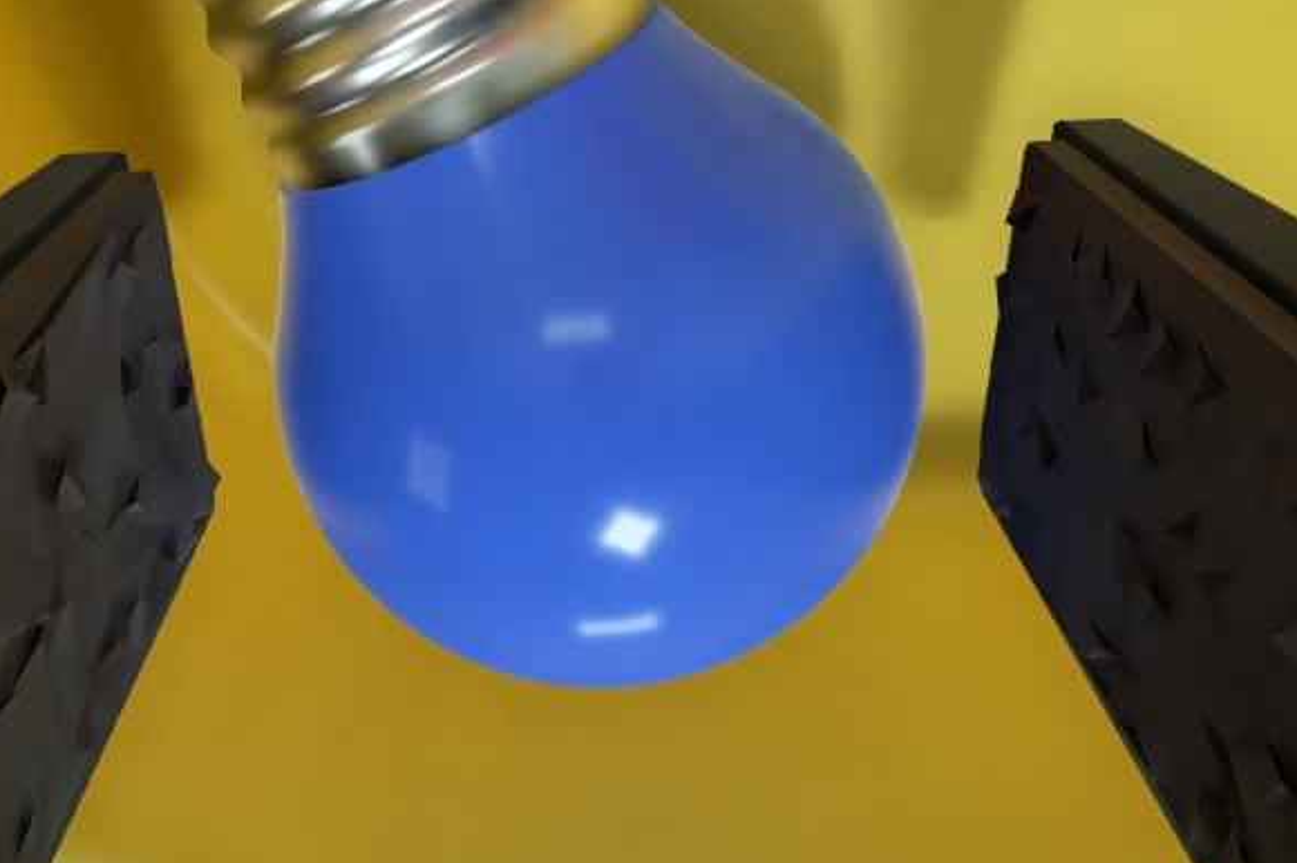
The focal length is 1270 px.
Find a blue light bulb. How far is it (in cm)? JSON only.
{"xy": [636, 450], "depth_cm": 6.6}
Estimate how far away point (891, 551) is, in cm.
11.9
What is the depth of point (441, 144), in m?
0.068
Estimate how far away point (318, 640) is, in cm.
10.9
